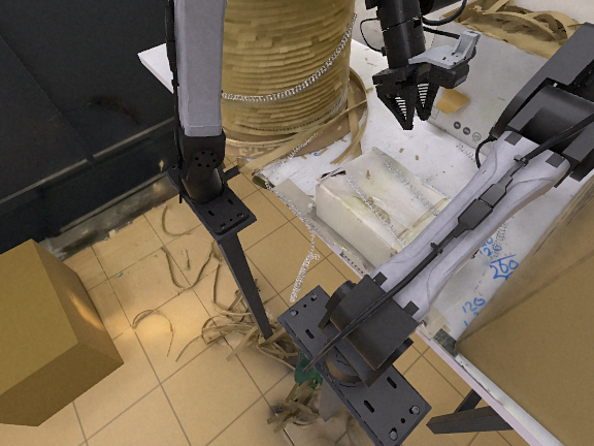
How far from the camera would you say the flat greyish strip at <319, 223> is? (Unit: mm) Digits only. 651
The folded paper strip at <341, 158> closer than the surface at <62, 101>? yep
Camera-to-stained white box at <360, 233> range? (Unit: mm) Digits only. 557
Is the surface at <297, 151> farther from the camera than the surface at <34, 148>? nope
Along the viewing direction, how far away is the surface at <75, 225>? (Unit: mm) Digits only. 1716
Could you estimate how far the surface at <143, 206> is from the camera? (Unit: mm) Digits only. 1815
